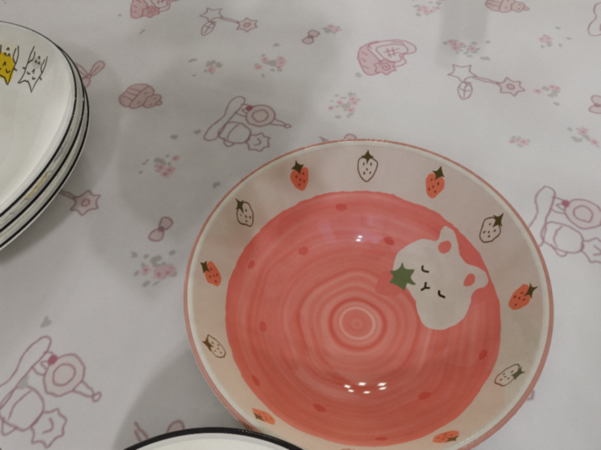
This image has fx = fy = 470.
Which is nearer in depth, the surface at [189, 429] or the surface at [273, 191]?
surface at [189, 429]
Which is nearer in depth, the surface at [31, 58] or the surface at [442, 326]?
surface at [442, 326]
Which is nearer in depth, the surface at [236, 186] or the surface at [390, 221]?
surface at [236, 186]
